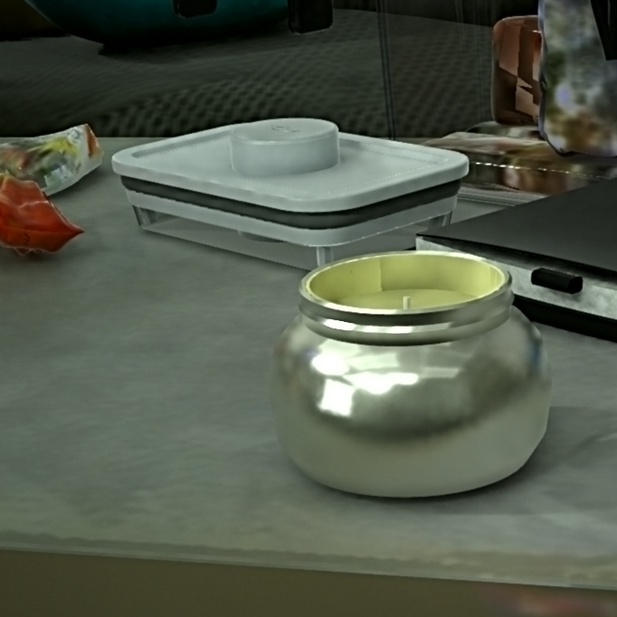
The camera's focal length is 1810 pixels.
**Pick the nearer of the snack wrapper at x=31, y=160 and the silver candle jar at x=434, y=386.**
the silver candle jar

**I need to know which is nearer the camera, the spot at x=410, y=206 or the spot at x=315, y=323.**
the spot at x=315, y=323

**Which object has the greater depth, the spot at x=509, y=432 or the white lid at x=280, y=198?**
the white lid at x=280, y=198

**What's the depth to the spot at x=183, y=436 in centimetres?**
approx. 60 centimeters

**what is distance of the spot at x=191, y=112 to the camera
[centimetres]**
approx. 122 centimeters

